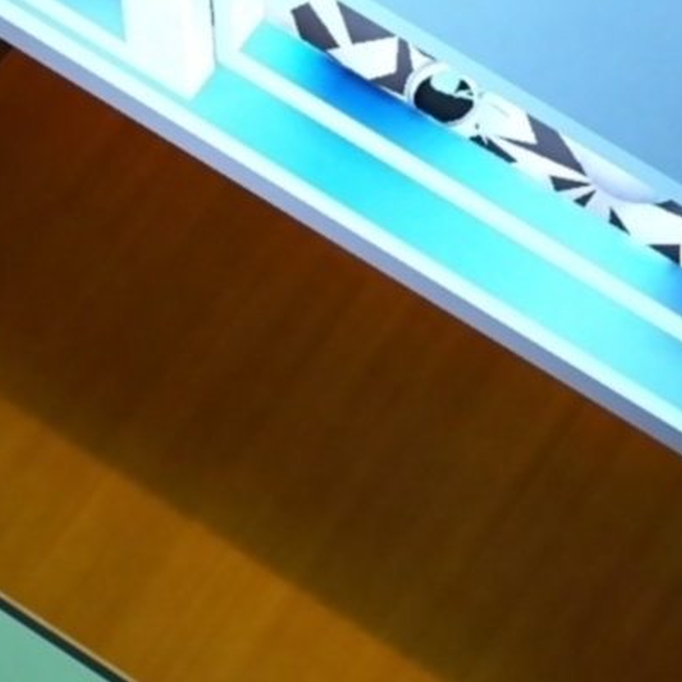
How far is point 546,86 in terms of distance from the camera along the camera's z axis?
1243 mm

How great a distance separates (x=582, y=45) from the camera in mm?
1250

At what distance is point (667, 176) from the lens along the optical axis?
122.9 cm

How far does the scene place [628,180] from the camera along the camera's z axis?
1909mm

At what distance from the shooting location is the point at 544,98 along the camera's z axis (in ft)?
4.07

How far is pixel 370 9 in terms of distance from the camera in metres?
1.26
